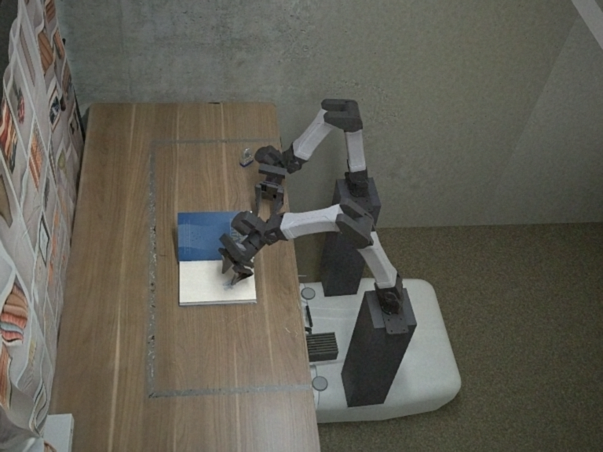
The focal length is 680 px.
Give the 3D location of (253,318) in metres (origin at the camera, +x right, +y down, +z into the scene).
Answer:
(-0.147, 0.287, 2.093)

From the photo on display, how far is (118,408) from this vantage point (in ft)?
6.136

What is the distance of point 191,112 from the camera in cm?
266.7

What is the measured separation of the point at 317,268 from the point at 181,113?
1066 millimetres

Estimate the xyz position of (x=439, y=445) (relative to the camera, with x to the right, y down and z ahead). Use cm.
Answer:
(56.6, 90.2, 278.5)

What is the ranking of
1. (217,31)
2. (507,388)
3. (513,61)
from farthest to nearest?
1. (507,388)
2. (513,61)
3. (217,31)

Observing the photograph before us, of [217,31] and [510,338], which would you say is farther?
[510,338]

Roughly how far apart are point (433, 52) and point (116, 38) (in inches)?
47.43

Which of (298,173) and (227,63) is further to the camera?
(298,173)

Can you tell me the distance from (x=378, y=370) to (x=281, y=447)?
60.9cm

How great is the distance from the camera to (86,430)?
71.77 inches

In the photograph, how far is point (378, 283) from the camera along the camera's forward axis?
2.039 metres

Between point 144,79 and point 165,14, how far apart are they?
30.7 cm

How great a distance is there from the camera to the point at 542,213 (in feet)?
11.692

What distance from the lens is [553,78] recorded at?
282.7 centimetres

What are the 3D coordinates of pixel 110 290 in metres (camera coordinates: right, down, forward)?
(-0.595, 0.202, 2.110)

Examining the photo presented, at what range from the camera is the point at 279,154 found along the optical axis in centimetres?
229.1

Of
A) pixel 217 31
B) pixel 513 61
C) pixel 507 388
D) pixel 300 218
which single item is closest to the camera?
pixel 300 218

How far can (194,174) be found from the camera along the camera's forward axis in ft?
8.060

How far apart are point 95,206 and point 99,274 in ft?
0.940

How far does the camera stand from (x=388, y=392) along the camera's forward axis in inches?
98.69

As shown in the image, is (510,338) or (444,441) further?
(510,338)

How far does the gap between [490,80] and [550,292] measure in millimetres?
1163
